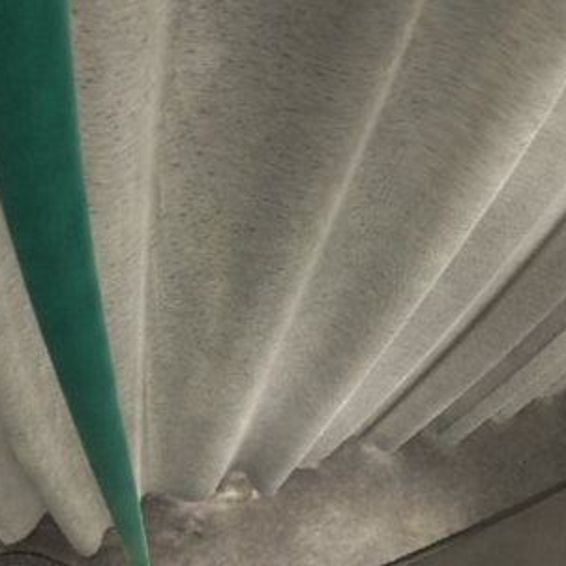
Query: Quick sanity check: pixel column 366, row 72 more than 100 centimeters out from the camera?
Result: no
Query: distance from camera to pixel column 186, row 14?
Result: 55 centimeters
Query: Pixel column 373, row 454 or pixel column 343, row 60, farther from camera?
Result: pixel column 373, row 454
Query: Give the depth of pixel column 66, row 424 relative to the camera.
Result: 107 centimeters
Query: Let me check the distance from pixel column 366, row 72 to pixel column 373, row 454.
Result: 186 centimeters
